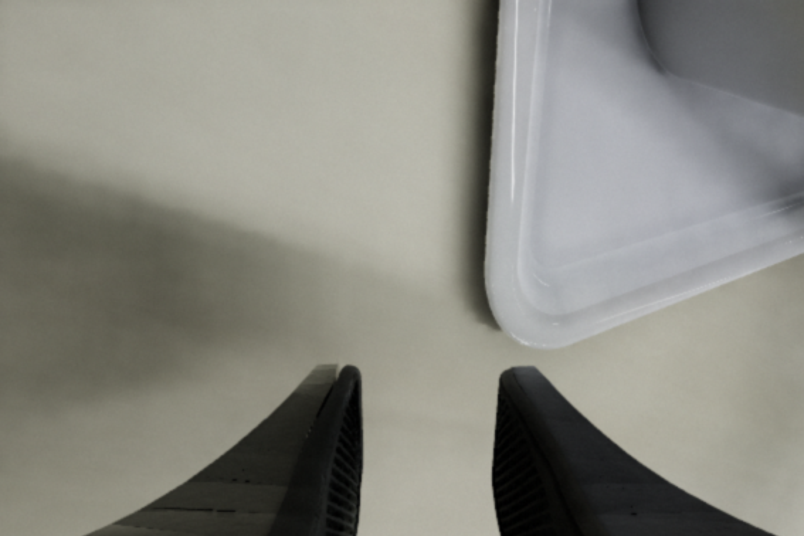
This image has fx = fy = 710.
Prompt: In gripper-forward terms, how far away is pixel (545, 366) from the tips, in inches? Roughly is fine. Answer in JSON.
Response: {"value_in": 3}

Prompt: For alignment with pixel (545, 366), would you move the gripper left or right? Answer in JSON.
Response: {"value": "right"}

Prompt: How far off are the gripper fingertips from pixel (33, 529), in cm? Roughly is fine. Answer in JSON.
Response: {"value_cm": 8}

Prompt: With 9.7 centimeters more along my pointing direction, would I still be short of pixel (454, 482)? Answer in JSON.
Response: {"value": false}

